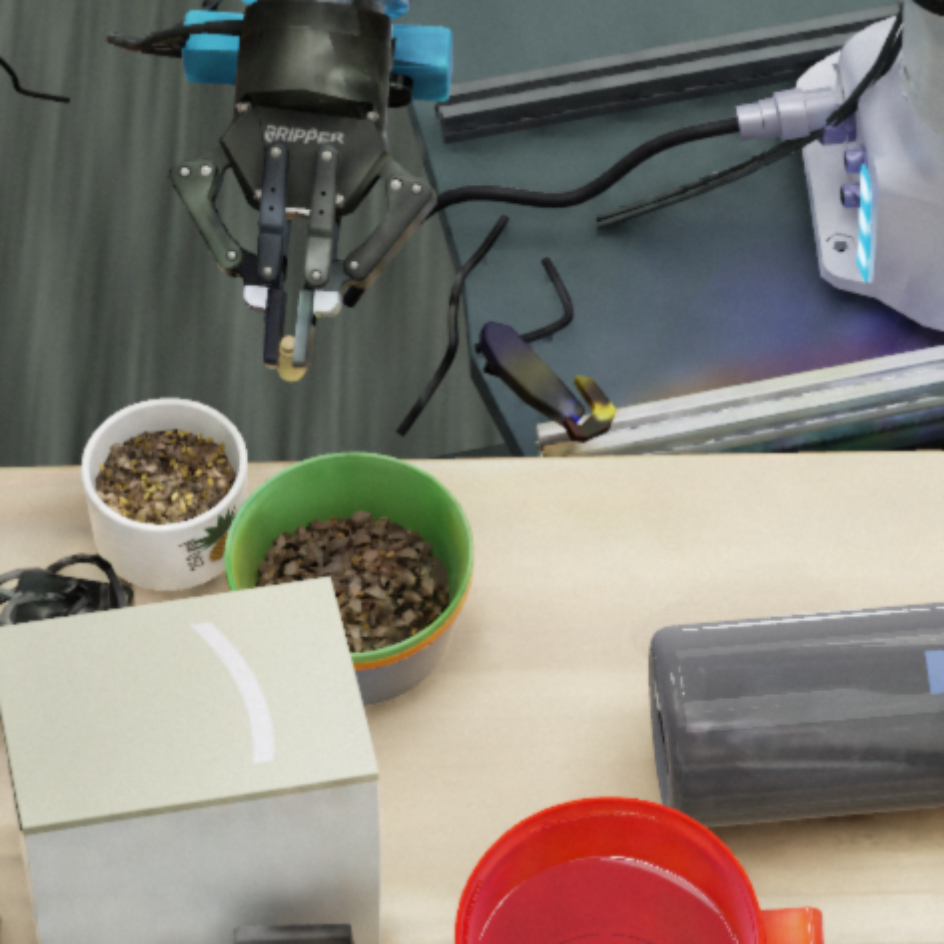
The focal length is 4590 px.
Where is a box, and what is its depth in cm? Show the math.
Position in the image: (130, 847)
Edges: (16, 819), (374, 759)
Size in the image = sqrt((374 - 16)^2 + (819 - 759)^2) = 363 px
Physical size ≈ 15.9 cm
Distance from the camera = focal length * physical size / size in the image = 4590 * 15.9 / 363 = 201.0 cm
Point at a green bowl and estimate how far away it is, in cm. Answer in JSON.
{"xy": [422, 505], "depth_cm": 222.7}
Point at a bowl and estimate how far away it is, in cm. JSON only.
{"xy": [392, 677], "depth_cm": 218.4}
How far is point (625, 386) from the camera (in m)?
2.556
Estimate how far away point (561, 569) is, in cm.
225.7
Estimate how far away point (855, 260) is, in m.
2.571
